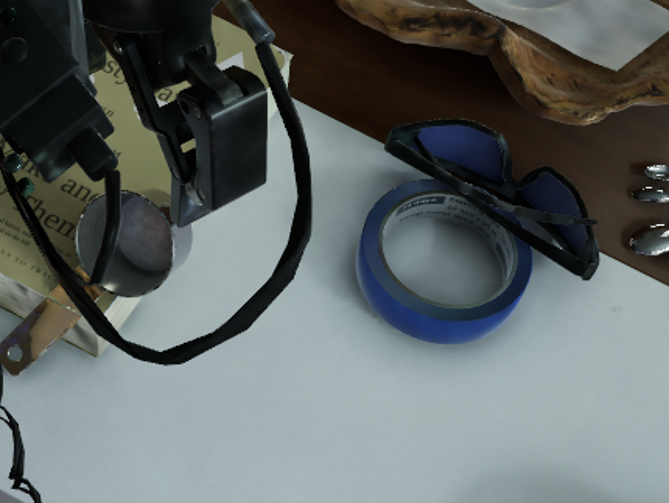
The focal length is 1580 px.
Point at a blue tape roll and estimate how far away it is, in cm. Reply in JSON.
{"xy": [381, 220], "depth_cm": 85.5}
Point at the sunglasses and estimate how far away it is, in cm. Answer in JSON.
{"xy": [577, 237], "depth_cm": 87.9}
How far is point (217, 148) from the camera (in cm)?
60.4
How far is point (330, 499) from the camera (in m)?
0.786
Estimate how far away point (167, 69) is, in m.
0.607
